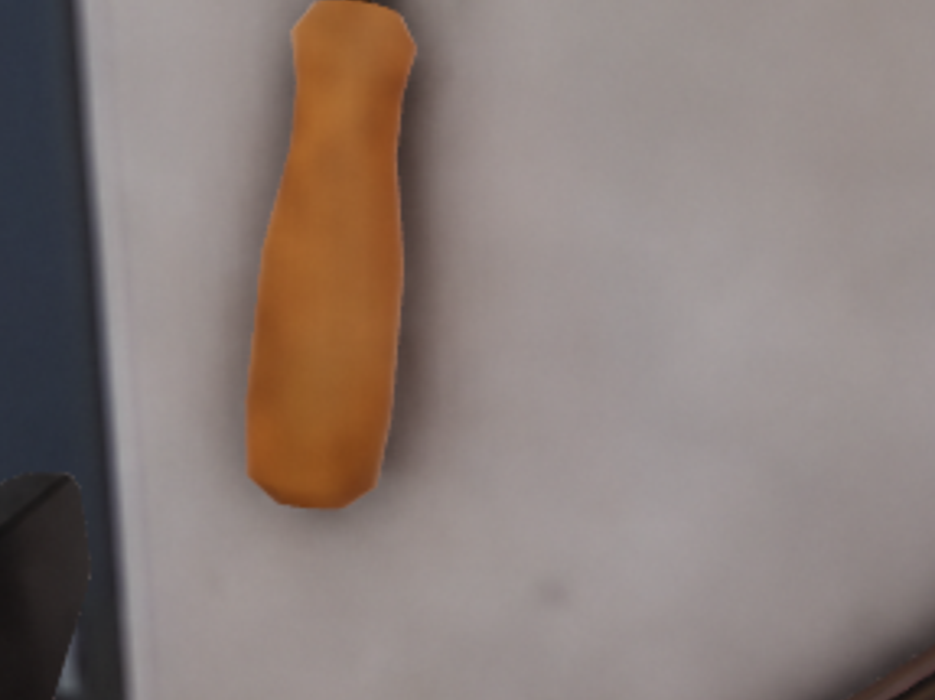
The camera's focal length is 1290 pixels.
Question: Is the orange handled screwdriver seen at (350, 200) at a distance of less than 30 cm from the tips of the gripper fingers? True or false?
Answer: True

Question: What's the approach-axis offset to the point at (324, 327) from the fingertips? Answer in a sentence.
Answer: For the fingertips to be even with the point at (324, 327), the arm must advance 13.8 cm.

Question: Is the target, the point at (324, 327), left or right of where the fingers are? Answer in a sentence.
Answer: The point at (324, 327) is positioned to the gripper's left.

